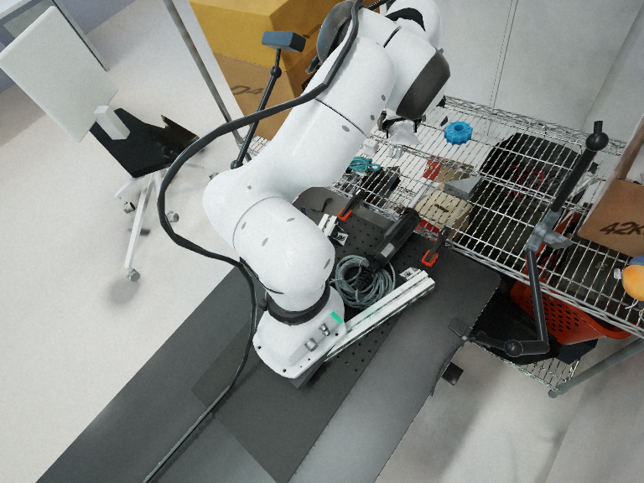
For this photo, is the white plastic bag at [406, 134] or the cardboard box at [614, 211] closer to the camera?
the cardboard box
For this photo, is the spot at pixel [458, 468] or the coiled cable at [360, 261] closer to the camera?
the coiled cable at [360, 261]
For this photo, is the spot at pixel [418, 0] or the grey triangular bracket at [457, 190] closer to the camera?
the spot at pixel [418, 0]
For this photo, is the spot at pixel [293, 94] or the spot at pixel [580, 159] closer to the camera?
the spot at pixel [580, 159]
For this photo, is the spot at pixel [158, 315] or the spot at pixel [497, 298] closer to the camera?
the spot at pixel [497, 298]
